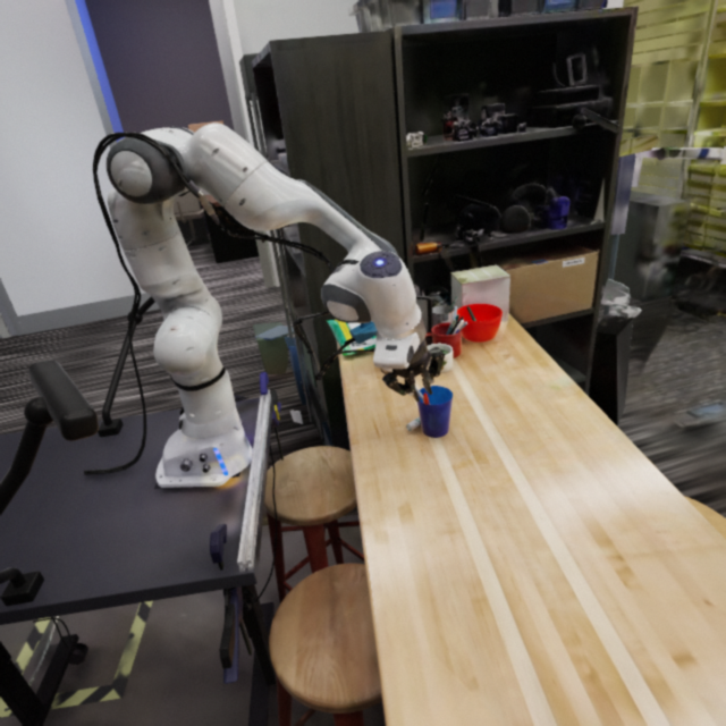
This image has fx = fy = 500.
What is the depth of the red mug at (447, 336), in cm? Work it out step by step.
Actual size ≈ 10.0 cm
Edges: (434, 326), (461, 346)
Apparent size = sqrt((461 - 434)^2 + (346 - 326)^2) = 34 px
Distance from the camera = focal length * actual size / apparent size = 500 * 10.0 / 34 = 147.1 cm
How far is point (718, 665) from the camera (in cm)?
65.5
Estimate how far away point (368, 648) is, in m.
1.046
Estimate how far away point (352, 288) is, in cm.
86.9
